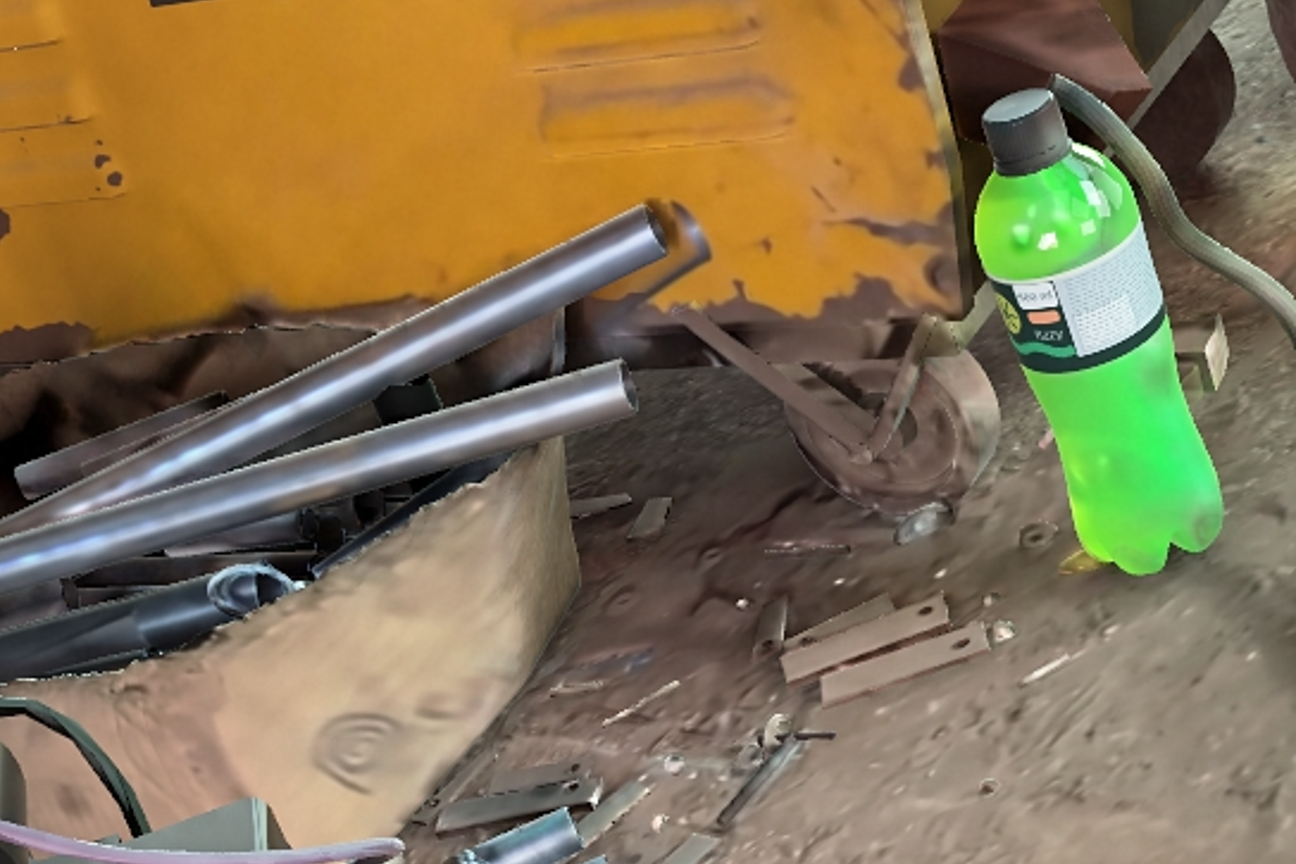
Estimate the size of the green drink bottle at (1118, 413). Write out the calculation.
Actual size ≈ 17.8 cm
Edge pixels: (1038, 173), (1167, 558)
Size in the image = sqrt((1167 - 1038)^2 + (558 - 173)^2) = 406 px
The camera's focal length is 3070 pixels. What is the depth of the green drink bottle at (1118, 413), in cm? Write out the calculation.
Depth = focal length * actual size / size in the image = 3070 * 17.8 / 406 = 134.6 cm
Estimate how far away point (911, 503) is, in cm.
143.9
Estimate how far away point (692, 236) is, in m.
1.37
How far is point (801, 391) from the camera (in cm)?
139.7
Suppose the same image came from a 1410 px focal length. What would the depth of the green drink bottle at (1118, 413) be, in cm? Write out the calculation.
Depth = focal length * actual size / size in the image = 1410 * 17.8 / 406 = 61.8 cm
